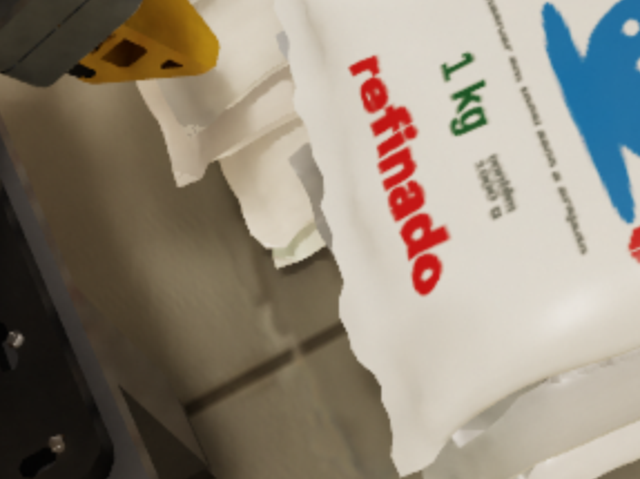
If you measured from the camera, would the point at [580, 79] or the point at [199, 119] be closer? The point at [580, 79]
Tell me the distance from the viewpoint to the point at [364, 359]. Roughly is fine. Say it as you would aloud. Eighteen inches
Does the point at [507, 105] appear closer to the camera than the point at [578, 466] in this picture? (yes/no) Yes
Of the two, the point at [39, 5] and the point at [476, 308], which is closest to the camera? The point at [39, 5]
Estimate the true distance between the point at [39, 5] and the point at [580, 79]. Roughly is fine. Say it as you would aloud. Seven inches
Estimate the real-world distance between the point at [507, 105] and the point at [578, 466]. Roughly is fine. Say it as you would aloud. Seven inches
